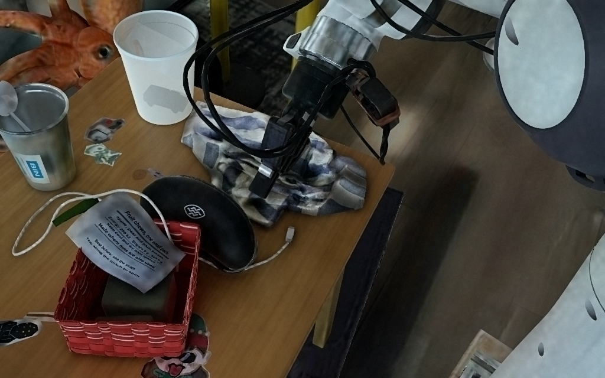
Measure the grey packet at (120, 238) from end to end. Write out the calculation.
Physical size: about 11.5 cm
Edge pixels: (91, 207), (160, 281)
Apparent size = sqrt((160 - 91)^2 + (281 - 207)^2) = 101 px
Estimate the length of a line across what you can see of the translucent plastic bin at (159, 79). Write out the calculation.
Physical size: about 16.6 cm
Edge pixels: (155, 10), (155, 123)
Apparent size = 123 - 10 = 113 px
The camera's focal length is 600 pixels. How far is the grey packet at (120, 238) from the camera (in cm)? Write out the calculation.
Distance = focal length * physical size / apparent size = 600 * 11.5 / 101 = 68.3 cm
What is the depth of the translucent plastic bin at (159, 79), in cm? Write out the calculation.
Distance = focal length * physical size / apparent size = 600 * 16.6 / 113 = 88.1 cm
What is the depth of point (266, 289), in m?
0.742
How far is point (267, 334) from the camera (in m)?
0.703
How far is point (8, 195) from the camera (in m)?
0.805
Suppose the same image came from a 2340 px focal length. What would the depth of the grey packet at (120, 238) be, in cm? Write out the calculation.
Distance = focal length * physical size / apparent size = 2340 * 11.5 / 101 = 266.4 cm
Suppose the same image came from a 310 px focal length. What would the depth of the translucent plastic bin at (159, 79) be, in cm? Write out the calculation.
Distance = focal length * physical size / apparent size = 310 * 16.6 / 113 = 45.5 cm
